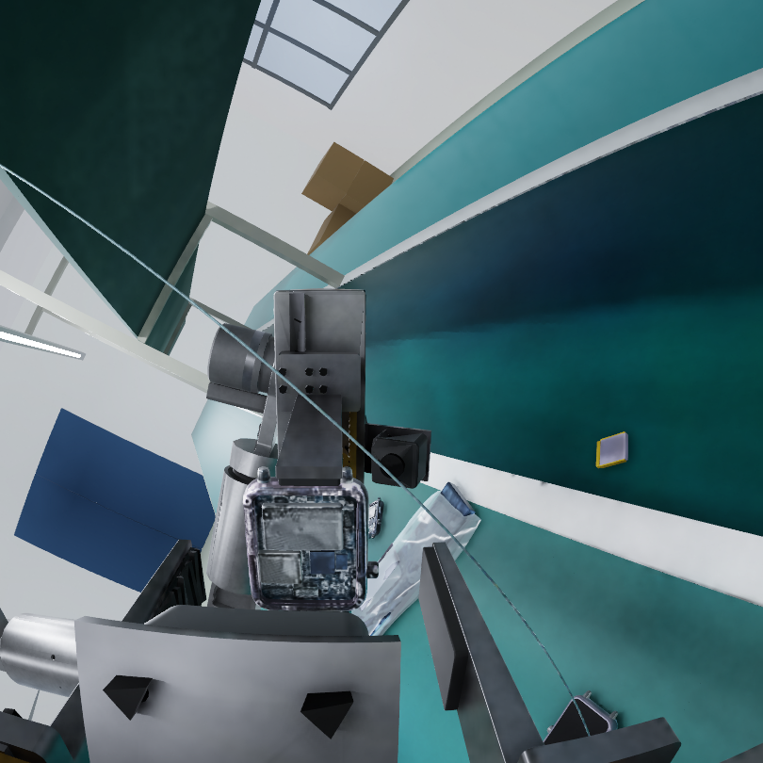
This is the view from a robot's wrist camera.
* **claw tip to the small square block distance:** 29cm
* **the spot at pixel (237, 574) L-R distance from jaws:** left by 9cm
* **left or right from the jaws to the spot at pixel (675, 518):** right
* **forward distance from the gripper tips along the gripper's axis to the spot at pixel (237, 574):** 27cm
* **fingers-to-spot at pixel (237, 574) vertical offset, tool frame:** down by 18cm
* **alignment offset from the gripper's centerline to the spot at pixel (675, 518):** right by 22cm / down by 5cm
